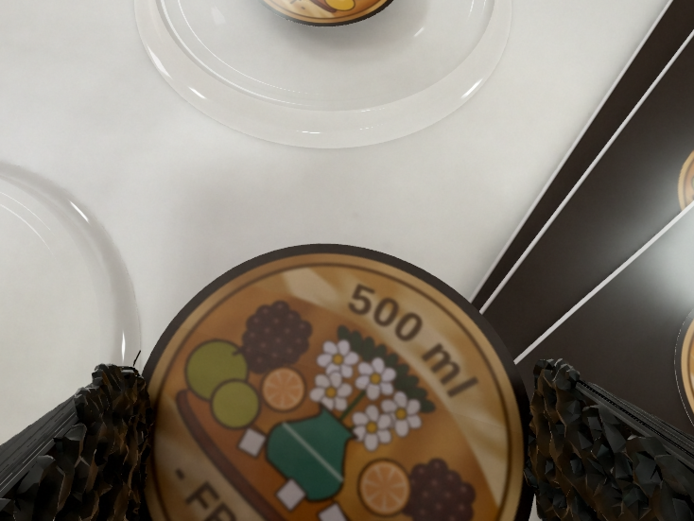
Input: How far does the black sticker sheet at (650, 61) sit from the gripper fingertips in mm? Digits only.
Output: 205
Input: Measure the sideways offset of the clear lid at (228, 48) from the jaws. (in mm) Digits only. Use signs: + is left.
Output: 31
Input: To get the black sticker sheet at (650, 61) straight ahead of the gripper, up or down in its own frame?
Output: up
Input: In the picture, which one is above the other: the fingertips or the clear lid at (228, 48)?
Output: the clear lid at (228, 48)
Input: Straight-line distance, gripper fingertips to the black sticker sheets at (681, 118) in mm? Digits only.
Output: 189
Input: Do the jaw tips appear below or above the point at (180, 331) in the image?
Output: below
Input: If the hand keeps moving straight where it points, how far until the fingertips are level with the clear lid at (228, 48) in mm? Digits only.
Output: 153
